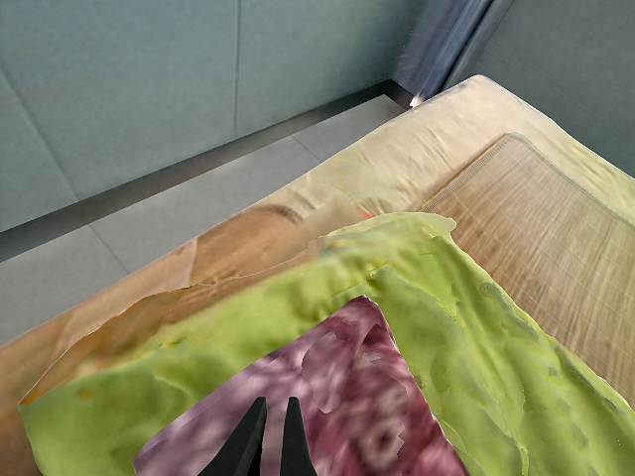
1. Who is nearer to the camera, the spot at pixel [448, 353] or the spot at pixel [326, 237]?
The spot at pixel [448, 353].
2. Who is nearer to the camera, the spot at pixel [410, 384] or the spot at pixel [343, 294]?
The spot at pixel [410, 384].
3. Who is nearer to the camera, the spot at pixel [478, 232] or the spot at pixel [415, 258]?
The spot at pixel [415, 258].
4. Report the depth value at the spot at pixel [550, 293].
Around 448 mm.
